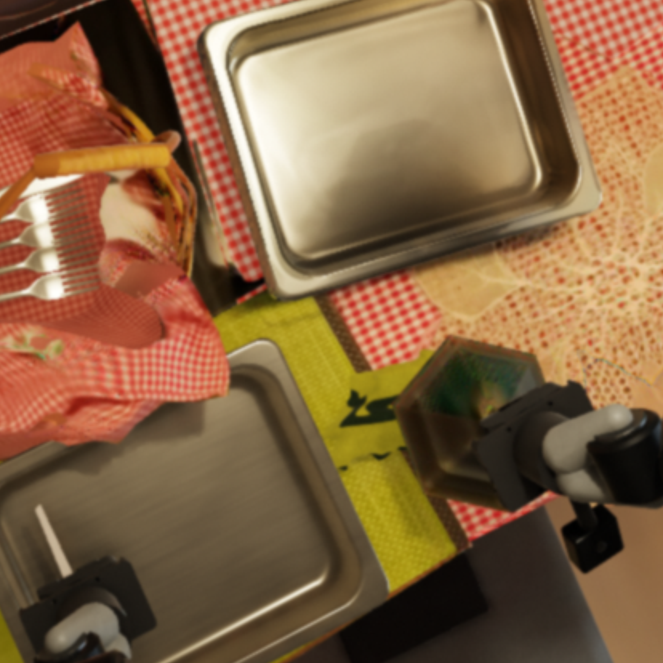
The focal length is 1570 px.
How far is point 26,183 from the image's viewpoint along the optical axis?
1.181 m

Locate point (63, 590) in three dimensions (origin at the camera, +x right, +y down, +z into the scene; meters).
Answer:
(-0.225, 0.216, 1.329)

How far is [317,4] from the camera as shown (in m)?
1.427

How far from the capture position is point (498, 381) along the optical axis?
4.641 ft

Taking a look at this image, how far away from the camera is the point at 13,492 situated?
1.451 m

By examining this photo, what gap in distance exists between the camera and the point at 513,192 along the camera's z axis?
153.3cm

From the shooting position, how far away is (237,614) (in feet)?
4.914

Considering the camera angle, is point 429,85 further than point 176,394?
Yes

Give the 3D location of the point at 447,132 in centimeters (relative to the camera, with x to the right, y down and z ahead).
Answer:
(11.2, -19.3, 151.7)

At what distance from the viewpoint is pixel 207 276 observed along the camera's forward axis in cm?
149.7

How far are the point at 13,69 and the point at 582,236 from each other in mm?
590

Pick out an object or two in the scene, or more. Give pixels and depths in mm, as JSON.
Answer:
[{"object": "red gingham basket cloth", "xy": [135, 330], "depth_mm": 1391}]

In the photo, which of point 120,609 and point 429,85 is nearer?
point 120,609

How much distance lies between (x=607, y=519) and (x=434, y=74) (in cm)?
46.7

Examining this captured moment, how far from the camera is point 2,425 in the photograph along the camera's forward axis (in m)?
1.358

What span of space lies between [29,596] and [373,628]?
0.765 m

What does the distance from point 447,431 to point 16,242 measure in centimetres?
42.4

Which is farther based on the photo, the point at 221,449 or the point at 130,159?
the point at 221,449
